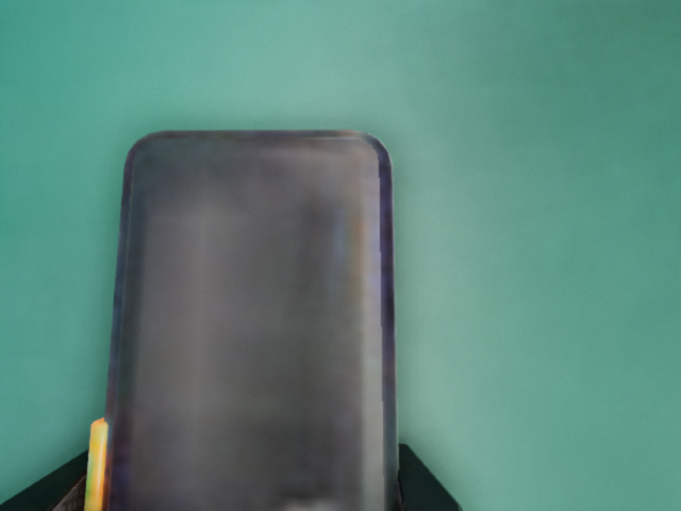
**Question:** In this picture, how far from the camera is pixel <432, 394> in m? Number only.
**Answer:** 0.100

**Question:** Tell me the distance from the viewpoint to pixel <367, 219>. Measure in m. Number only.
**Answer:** 0.087

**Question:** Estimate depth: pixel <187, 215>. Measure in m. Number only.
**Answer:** 0.089

